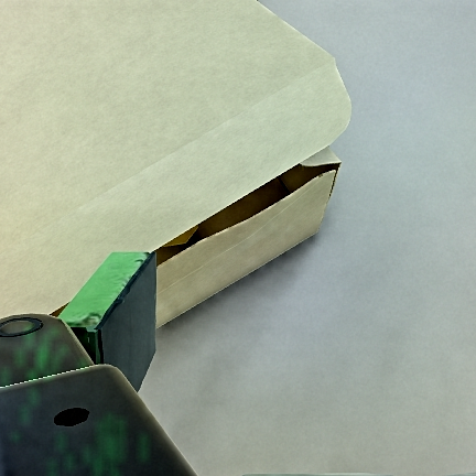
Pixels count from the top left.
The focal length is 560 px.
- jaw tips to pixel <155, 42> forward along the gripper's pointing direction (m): 0.115
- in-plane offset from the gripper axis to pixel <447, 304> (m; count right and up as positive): [0.087, -0.067]
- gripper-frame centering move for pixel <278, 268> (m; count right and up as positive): [-0.003, -0.049]
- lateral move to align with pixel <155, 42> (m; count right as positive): -0.053
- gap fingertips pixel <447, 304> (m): 0.204
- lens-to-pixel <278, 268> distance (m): 0.306
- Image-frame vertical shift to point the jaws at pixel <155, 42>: up
